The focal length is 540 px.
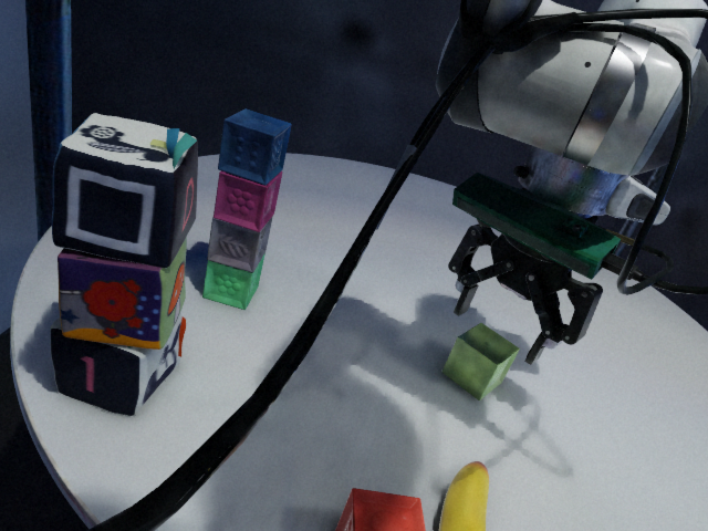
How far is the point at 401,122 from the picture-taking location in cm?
128.0

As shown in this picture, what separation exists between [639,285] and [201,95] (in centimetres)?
120.7

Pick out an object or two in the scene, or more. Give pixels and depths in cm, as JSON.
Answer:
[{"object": "black-and-white toy cube", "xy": [149, 188], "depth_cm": 35.3}, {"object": "lime green cube", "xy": [477, 347], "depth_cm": 59.5}, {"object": "grey cube", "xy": [236, 241], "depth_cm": 58.8}, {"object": "magenta cube", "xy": [252, 208], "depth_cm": 56.3}, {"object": "multicolored toy cube", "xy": [143, 306], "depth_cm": 40.3}, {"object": "dark blue cube", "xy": [258, 157], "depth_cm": 53.9}]

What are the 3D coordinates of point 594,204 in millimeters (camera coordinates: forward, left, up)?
(470, -207, 53)

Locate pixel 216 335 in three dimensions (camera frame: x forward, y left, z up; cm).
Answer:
(57.9, 14.9, -7.6)

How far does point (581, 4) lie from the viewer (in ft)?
3.636

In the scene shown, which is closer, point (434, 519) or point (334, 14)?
point (434, 519)

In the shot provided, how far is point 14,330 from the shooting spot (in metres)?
0.511

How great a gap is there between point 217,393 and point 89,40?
1.185 metres

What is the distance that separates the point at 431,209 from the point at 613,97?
0.695 m

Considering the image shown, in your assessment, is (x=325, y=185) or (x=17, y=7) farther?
(x=17, y=7)

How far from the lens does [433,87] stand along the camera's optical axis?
4.042ft

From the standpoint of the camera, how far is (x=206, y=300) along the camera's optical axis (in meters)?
0.626

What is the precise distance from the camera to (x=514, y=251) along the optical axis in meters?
0.544

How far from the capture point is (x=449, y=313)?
2.424 feet

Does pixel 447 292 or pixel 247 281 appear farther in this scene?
pixel 447 292

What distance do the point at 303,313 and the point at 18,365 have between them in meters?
0.301

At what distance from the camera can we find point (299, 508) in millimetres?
431
